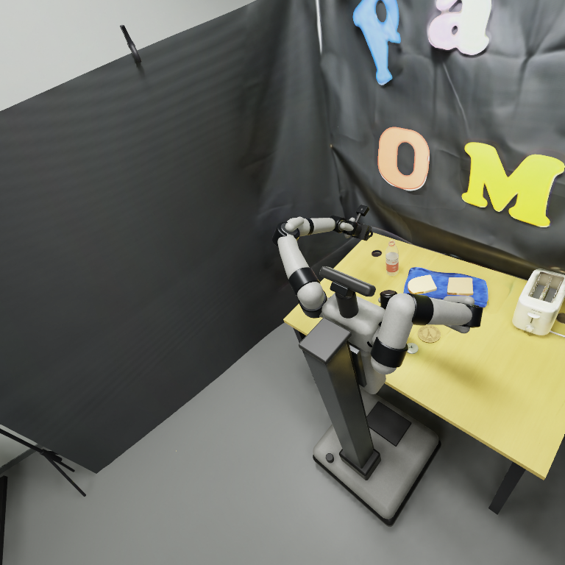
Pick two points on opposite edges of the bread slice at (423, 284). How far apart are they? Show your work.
Real size: about 12.2 cm
Edges: (408, 288), (433, 282)
Size in pixels = sqrt((433 - 408)^2 + (288 - 282)^2) = 26 px
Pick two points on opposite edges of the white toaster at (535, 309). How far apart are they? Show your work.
Real size: about 26.2 cm
Edges: (527, 331), (552, 271)
Size in pixels = sqrt((552 - 527)^2 + (331 - 271)^2) = 65 px
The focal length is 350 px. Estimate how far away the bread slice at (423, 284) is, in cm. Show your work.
Distance = focal length * real size / size in pixels = 350 * 12.2 / 26 = 164.2 cm
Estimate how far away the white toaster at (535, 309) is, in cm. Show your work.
Distance = focal length * real size / size in pixels = 350 * 26.2 / 65 = 141.1 cm
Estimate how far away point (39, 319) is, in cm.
163.1
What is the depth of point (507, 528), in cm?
157.9
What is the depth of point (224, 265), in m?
2.20
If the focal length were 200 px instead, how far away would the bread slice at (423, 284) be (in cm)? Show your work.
Distance = focal length * real size / size in pixels = 200 * 12.2 / 26 = 93.8 cm
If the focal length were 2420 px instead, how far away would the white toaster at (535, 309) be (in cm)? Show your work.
Distance = focal length * real size / size in pixels = 2420 * 26.2 / 65 = 975.4 cm
